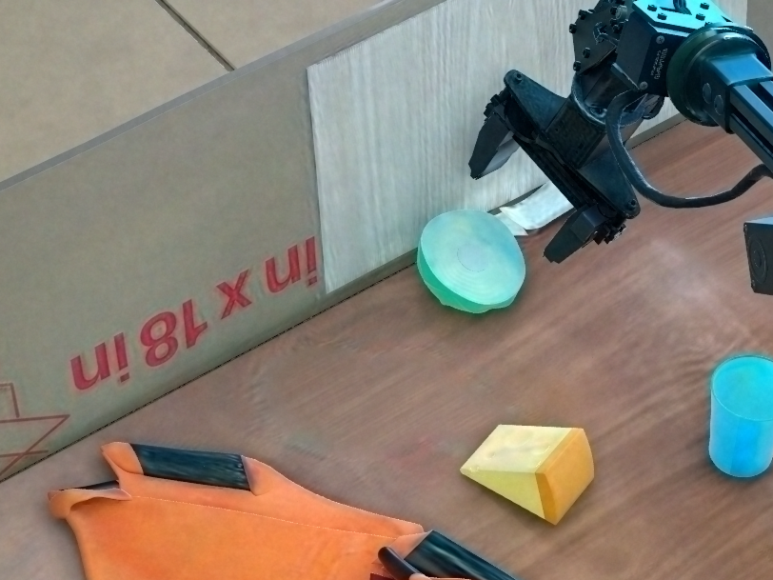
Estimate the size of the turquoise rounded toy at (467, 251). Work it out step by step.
True size ≈ 6.0 cm
Endpoints: (457, 210), (483, 312)
Size in the image = √((483 − 457)² + (312 − 210)²) = 105 px
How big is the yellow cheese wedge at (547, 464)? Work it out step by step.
True size ≈ 5.7 cm
Endpoints: (491, 434), (586, 486)
Size in the image = √((586 − 491)² + (486 − 434)²) = 108 px
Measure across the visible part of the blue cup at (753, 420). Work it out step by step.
True size ≈ 6.2 cm
Endpoints: (752, 476), (755, 355)
Size in the image = √((755 − 752)² + (476 − 355)²) = 121 px
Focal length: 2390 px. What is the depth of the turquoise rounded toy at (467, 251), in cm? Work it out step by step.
Depth = focal length × true size ÷ size in the image = 2390 × 6.0 ÷ 105 = 136.6 cm
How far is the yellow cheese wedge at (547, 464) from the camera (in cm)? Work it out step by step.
Depth = focal length × true size ÷ size in the image = 2390 × 5.7 ÷ 108 = 126.1 cm
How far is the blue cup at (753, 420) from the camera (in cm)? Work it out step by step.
Depth = focal length × true size ÷ size in the image = 2390 × 6.2 ÷ 121 = 122.5 cm
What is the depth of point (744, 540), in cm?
118.5
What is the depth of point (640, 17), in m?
1.09
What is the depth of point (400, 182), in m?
1.28
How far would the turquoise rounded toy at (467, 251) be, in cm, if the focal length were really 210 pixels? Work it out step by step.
Depth = focal length × true size ÷ size in the image = 210 × 6.0 ÷ 105 = 12.0 cm
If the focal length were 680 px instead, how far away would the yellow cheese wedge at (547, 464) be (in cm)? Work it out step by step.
Depth = focal length × true size ÷ size in the image = 680 × 5.7 ÷ 108 = 35.9 cm
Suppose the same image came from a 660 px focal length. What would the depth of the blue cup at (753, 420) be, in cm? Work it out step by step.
Depth = focal length × true size ÷ size in the image = 660 × 6.2 ÷ 121 = 33.8 cm
